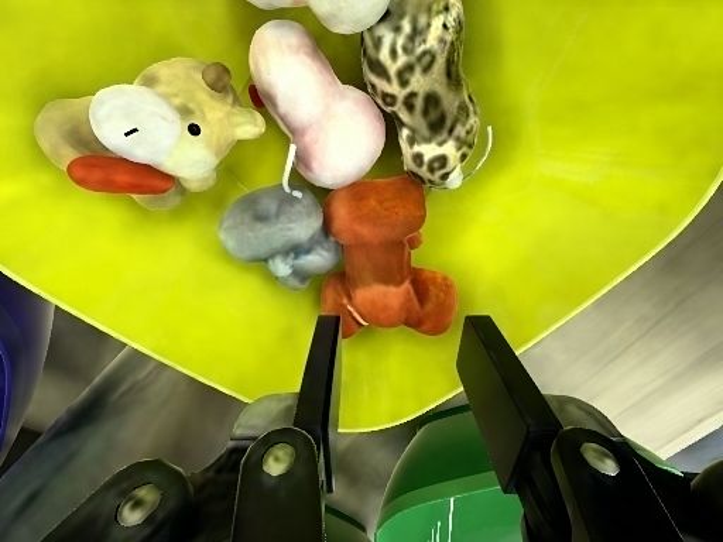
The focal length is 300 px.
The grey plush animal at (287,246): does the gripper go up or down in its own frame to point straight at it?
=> up
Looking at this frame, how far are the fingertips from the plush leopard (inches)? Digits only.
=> 3.8
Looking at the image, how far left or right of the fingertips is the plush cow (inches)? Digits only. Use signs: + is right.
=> -3.0
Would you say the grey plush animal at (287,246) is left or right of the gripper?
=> left
